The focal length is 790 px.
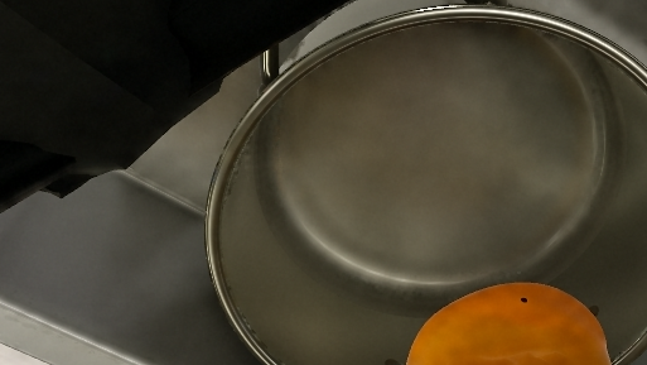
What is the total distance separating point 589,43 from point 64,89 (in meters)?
0.162

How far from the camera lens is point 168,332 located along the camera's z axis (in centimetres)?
23.1

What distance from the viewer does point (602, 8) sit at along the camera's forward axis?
0.236 metres

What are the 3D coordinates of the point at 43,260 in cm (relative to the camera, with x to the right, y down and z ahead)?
(-7.8, 2.2, 22.7)

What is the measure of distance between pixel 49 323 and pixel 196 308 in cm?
4.5

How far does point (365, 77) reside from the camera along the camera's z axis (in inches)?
9.81

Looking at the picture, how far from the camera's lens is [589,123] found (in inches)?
9.93

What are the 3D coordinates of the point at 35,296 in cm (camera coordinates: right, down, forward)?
(-7.7, 3.0, 21.7)

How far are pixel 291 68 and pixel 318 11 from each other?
149 millimetres

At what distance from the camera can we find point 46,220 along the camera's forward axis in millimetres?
238

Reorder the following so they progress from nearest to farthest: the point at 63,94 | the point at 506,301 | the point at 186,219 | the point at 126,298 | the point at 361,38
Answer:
1. the point at 63,94
2. the point at 506,301
3. the point at 361,38
4. the point at 126,298
5. the point at 186,219

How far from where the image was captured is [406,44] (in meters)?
0.243

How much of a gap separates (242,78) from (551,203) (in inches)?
4.41

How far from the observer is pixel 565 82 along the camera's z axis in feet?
0.810

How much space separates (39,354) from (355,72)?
12.2 centimetres

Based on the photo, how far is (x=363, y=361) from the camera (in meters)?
0.251

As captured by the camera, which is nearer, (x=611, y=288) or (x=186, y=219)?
(x=611, y=288)

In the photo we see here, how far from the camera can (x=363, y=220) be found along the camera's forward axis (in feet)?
0.898

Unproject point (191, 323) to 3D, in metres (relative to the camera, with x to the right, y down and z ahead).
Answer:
(-0.039, 0.042, 0.238)

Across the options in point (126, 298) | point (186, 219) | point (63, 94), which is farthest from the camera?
point (186, 219)

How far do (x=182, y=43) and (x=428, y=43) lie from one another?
211 millimetres

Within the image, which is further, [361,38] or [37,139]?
[361,38]

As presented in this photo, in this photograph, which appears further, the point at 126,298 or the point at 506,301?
the point at 126,298
